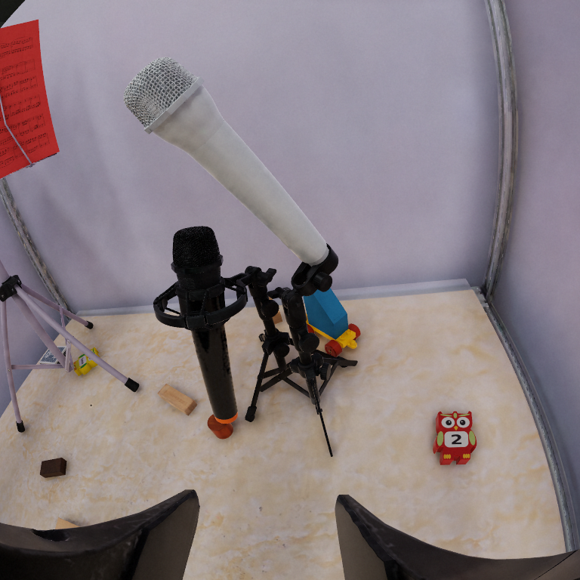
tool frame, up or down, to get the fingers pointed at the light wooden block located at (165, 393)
You'd move down.
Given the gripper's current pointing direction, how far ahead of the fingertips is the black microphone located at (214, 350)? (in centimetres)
Estimated 19.1 centimetres.
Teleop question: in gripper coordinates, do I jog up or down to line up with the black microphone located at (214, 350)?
It's down in the gripper's frame.
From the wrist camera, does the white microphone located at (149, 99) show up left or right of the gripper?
Confirmed: left.
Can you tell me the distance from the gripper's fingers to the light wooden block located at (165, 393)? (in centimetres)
It's 41.2 centimetres.
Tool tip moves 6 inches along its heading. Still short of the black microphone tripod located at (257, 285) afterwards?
yes
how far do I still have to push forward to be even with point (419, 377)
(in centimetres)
Around 26.3 centimetres forward.
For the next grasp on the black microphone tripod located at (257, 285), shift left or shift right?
Left, I think.
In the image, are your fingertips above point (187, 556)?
Yes.
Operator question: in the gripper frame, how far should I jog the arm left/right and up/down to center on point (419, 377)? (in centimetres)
The gripper should go 21.0 centimetres right and 14.6 centimetres down.
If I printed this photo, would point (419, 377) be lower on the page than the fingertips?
No.
